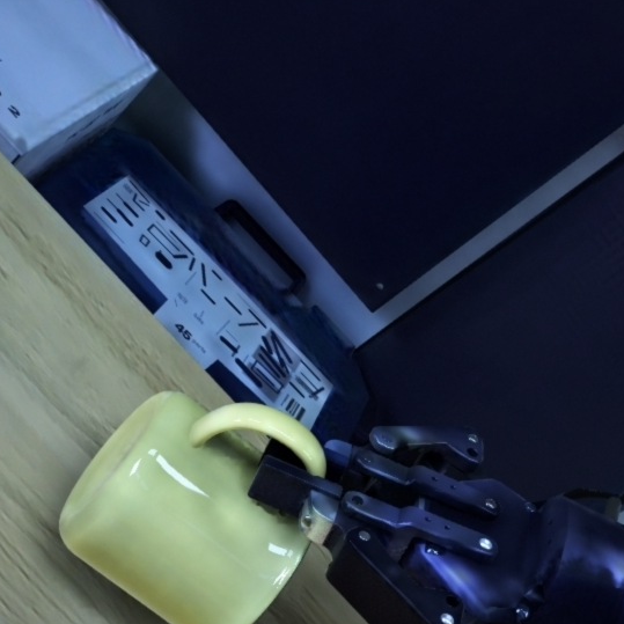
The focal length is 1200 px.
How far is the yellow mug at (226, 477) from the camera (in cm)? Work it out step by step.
Physical span: about 10.7 cm
Opposite edges: (128, 593), (282, 412)
Apparent span = sqrt((282 - 128)^2 + (593 - 412)^2) = 238 px
Distance = focal length * physical span / apparent span = 1200 * 10.7 / 238 = 53.9 cm
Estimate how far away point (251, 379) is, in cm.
111.4
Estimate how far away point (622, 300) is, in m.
1.19
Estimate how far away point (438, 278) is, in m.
1.24
